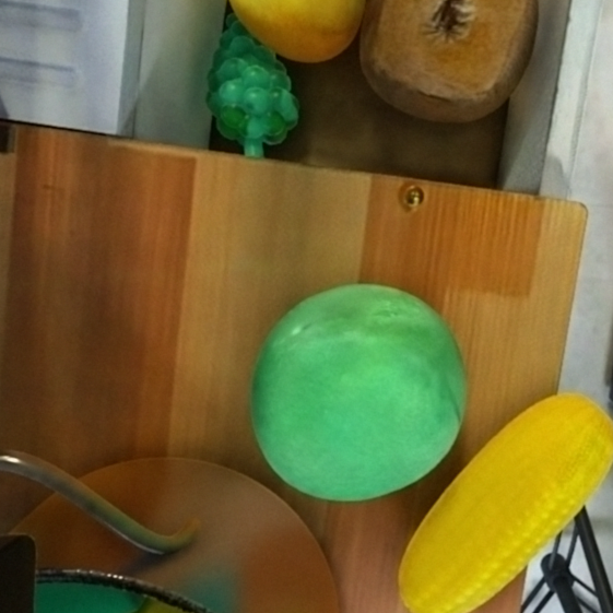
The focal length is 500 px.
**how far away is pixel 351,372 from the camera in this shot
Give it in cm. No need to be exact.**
It's 12 centimeters away.

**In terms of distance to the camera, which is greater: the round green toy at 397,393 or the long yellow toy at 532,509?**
The long yellow toy, by depth.

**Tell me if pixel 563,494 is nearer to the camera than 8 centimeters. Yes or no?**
no

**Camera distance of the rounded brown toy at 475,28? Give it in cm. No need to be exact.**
I'd say 17 centimeters.

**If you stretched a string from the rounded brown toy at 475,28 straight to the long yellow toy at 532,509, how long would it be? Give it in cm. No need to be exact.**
Close to 17 centimeters.

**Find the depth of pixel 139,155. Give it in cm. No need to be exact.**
I'd say 18 centimeters.

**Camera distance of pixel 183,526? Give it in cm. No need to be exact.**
I'd say 16 centimeters.

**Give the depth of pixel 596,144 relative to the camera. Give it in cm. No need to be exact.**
65 centimeters.

